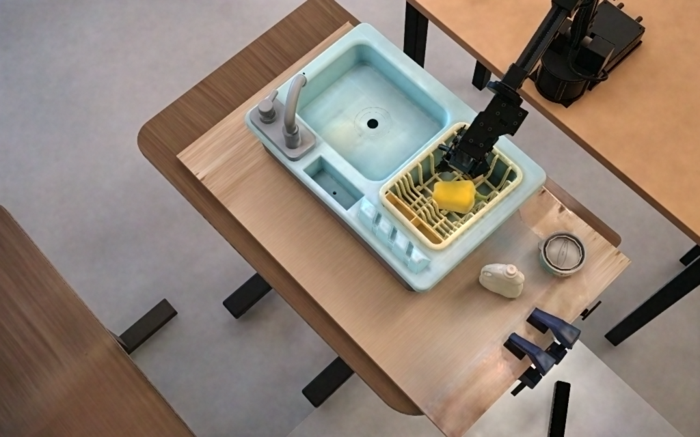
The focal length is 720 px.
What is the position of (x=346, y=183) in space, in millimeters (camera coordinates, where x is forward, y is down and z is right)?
(1077, -52, -5)

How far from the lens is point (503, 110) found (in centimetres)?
88.7

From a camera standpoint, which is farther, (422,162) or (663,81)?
(663,81)

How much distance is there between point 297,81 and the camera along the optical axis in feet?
3.342

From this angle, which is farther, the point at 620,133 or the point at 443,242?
the point at 620,133

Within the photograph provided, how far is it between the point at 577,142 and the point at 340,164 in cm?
41.6

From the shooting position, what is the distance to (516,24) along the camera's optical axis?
1.280 m

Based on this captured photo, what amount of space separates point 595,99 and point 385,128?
363 mm

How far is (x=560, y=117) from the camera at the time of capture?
1.204 m

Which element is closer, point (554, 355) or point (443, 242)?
point (443, 242)

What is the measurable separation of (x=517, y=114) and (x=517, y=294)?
292mm

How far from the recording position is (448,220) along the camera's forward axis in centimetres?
106.9

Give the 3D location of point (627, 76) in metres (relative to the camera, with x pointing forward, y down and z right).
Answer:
(1.230, -0.243, 0.472)

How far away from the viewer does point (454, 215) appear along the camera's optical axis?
1.087m

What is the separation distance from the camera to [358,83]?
3.912 feet

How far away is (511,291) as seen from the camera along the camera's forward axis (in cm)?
103.6

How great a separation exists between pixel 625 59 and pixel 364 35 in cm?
45.9
